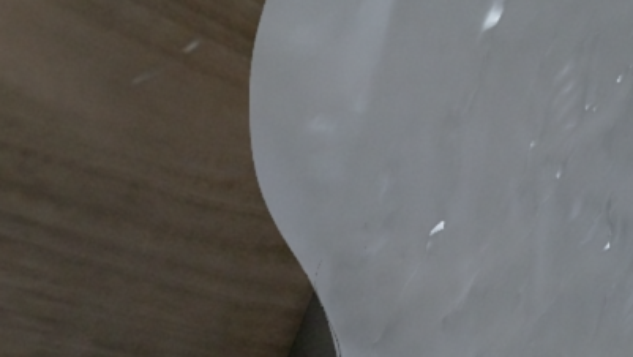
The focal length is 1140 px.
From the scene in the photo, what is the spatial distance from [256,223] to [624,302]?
0.359 ft

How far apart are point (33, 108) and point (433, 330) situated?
0.370ft

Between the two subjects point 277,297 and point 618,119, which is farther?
point 277,297

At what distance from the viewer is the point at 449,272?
19.5 centimetres

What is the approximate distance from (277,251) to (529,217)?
140mm

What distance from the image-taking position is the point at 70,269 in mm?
283

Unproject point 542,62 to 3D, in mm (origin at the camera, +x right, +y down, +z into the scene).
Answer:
(40, -21, 203)

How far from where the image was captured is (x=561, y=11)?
0.20 meters

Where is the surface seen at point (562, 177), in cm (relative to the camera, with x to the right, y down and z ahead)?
(5.1, 0.0, 23.8)

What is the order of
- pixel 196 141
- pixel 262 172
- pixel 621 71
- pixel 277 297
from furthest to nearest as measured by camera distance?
pixel 277 297 → pixel 196 141 → pixel 621 71 → pixel 262 172

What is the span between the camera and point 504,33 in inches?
7.44

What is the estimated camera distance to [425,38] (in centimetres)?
16.7

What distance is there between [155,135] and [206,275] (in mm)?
50

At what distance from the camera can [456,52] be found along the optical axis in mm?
176

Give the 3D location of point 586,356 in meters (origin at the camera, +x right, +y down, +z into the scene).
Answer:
(0.065, 0.042, 0.273)

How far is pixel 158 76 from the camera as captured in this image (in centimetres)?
28.9

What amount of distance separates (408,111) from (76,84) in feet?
0.41

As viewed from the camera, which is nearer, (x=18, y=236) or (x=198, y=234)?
(x=18, y=236)

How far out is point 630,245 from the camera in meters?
0.27

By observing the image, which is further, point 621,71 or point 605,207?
point 605,207

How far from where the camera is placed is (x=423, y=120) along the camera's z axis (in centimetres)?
17.1

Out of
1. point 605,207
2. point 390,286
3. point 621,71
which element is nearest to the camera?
point 390,286

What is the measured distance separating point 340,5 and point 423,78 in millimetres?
22
